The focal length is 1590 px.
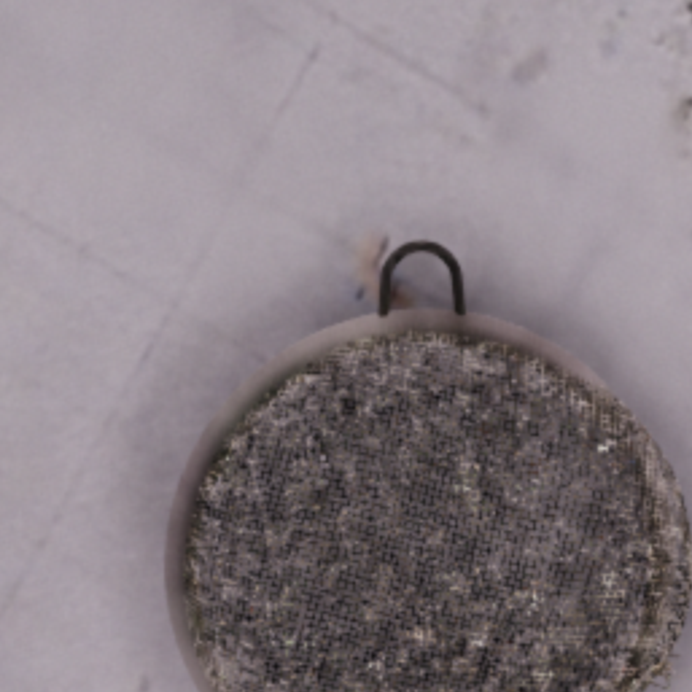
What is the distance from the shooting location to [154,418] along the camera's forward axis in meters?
0.222

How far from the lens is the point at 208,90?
0.218 m

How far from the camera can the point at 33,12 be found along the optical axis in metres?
0.218

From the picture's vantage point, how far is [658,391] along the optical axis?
21.8 cm

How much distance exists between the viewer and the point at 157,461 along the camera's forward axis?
0.222 m

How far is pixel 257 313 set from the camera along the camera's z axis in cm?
22.0

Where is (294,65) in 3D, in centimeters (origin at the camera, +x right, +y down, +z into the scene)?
(-0.7, -3.7, 21.7)

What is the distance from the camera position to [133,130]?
0.717 feet

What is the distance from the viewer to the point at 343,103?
0.712 ft

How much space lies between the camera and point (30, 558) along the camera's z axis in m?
0.224

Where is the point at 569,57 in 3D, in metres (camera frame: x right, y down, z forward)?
(0.030, -0.038, 0.215)

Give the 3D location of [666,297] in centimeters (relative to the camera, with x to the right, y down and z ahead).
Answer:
(4.4, -0.7, 21.7)
